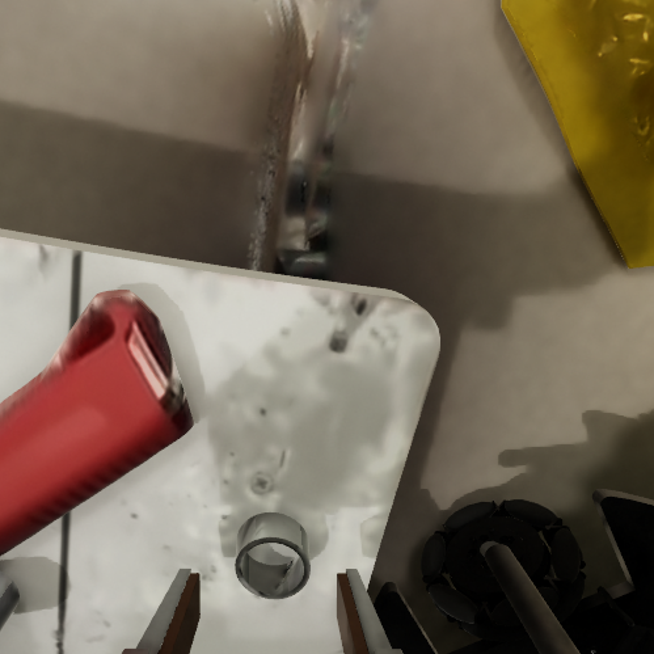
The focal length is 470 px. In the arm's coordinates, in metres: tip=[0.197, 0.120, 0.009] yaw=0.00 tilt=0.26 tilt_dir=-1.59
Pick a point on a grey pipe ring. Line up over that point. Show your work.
Grey pipe ring: at (257, 579)
Going straight down, the gripper lands at: (270, 545)
Error right in the picture ≈ -0.004 m
Error up in the picture ≈ -0.006 m
Picture right, in the arm's axes = (cos(yaw), sin(yaw)) = (cos(0.00), sin(0.00)) = (1.000, 0.000)
Picture up, in the arm's axes = (-sin(yaw), cos(yaw)) = (0.000, 1.000)
Move = error right · picture right + error up · picture up = -0.004 · (1.000, 0.000) + (-0.006) · (0.000, 1.000) = (-0.004, -0.006) m
Goal = tip + move = (0.197, 0.120) + (-0.004, -0.006) = (0.193, 0.114) m
Distance to move = √((-0.004)² + (-0.006)²) = 0.007 m
Already lined up (within 0.02 m)? 0.007 < 0.02, so yes
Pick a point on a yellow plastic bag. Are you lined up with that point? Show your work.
Yellow plastic bag: at (598, 11)
Going straight down, the gripper lands at: (270, 545)
Error right in the picture ≈ 0.222 m
Error up in the picture ≈ 0.250 m
Picture right, in the arm's axes = (cos(yaw), sin(yaw)) = (cos(0.00), sin(0.00)) = (1.000, 0.000)
Picture up, in the arm's axes = (-sin(yaw), cos(yaw)) = (0.000, 1.000)
Move = error right · picture right + error up · picture up = 0.222 · (1.000, 0.000) + 0.250 · (0.000, 1.000) = (0.222, 0.250) m
Goal = tip + move = (0.197, 0.120) + (0.222, 0.250) = (0.419, 0.370) m
Distance to move = √(0.222² + 0.250²) = 0.334 m
Lined up (within 0.02 m)? 0.334 ≥ 0.02, so no
